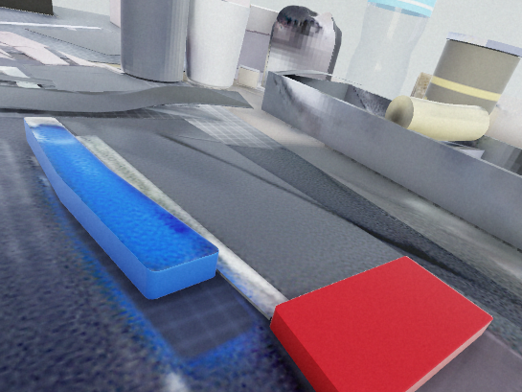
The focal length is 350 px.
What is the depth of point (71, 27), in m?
0.62
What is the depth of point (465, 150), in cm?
34.0
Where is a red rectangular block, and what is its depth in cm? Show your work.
Position in the image: (397, 344)
Opposite edges: (338, 280), (425, 382)
Apparent span = √((425 − 338)² + (382 − 280)²) = 134 px
True span ≈ 4.9 cm
Distance = focal length × true span / apparent span = 350 × 4.9 / 134 = 12.8 cm
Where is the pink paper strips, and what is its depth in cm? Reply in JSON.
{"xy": [24, 43], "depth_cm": 43.7}
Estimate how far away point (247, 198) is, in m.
0.22
